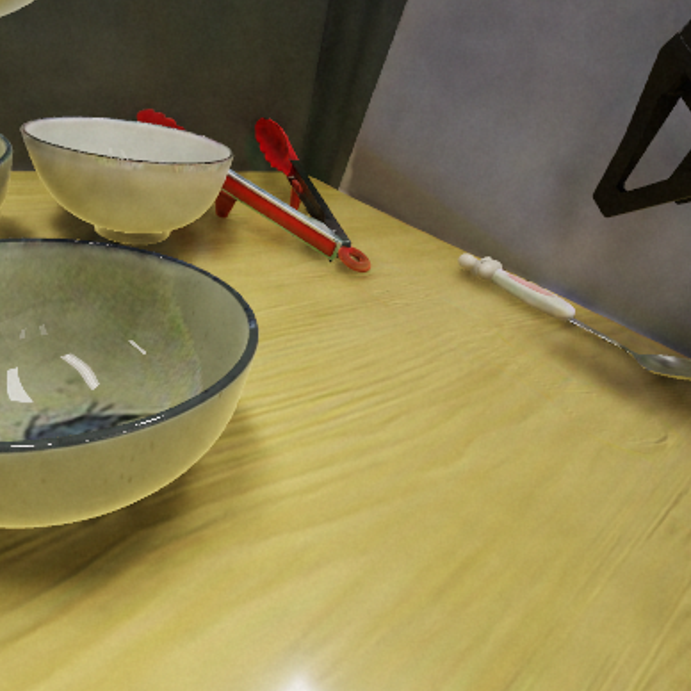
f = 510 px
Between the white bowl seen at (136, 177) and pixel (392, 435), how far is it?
about 20.0 centimetres
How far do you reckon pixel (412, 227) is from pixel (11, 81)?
about 36.1 centimetres
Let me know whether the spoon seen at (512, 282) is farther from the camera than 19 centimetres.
yes
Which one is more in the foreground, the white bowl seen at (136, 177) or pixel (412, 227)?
the white bowl seen at (136, 177)
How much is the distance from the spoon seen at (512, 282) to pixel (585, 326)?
about 5.9 centimetres
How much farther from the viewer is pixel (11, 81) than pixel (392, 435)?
about 14.9 centimetres
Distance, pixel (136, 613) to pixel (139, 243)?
about 25.9 centimetres
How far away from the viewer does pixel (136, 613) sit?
about 13.4 centimetres
